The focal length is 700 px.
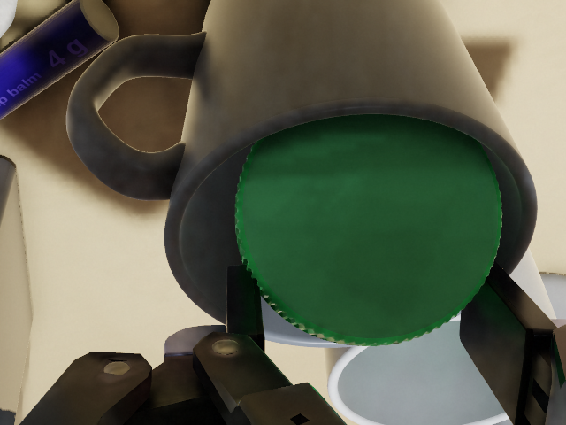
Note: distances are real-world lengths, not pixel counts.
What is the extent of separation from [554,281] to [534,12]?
0.142 metres

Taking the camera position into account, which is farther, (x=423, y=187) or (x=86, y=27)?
(x=86, y=27)

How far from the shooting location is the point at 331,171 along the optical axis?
15.4 centimetres

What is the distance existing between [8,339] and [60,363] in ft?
0.330

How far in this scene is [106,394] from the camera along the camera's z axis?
108 millimetres

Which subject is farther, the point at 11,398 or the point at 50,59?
the point at 11,398

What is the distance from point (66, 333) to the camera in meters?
0.347

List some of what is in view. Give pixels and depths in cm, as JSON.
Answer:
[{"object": "blue lip balm", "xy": [19, 64], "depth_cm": 21.3}]

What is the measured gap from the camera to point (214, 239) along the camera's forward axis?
19.7 centimetres

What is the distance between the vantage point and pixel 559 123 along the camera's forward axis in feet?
0.857

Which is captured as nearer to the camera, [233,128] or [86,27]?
[233,128]

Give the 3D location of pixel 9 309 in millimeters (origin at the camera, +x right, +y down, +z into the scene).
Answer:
(-106, 38, 269)

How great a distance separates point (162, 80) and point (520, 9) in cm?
11.9

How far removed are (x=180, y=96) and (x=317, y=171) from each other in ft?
0.345

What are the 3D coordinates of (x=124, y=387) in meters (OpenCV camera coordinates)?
(-0.025, 0.028, 0.110)

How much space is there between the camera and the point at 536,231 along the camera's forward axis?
1.003 feet

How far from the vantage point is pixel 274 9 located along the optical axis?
17.2 cm

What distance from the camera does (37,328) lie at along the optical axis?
0.343 meters
